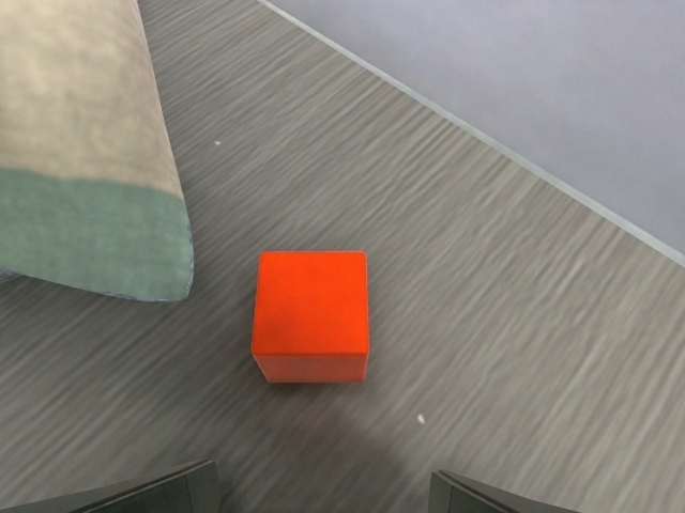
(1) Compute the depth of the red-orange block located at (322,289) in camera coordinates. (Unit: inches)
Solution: About 4.3 inches
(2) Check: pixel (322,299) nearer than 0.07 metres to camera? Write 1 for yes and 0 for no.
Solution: 0
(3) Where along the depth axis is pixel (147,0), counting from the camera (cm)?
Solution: About 20.0 centimetres
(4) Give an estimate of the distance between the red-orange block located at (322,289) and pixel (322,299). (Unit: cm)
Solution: About 0.3 centimetres
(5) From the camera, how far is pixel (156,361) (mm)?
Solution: About 126 millimetres
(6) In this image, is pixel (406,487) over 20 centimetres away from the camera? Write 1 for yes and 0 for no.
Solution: 0
